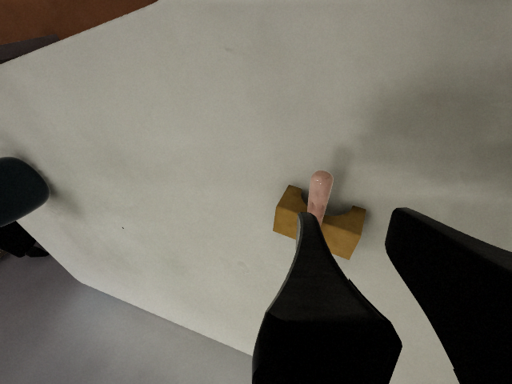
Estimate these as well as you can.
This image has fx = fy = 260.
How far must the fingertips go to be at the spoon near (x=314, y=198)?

36 millimeters

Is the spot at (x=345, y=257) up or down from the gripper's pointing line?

down

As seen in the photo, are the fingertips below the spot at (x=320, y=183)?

yes

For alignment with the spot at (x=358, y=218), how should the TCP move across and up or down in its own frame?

29 millimeters to the right and 30 millimeters down

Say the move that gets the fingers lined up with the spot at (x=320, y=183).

6 millimeters to the left and 7 millimeters up

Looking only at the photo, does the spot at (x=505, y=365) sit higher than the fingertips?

no

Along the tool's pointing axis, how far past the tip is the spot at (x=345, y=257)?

47 millimeters

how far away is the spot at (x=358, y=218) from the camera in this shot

177 millimeters

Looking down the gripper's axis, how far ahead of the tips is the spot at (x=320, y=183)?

31 millimeters

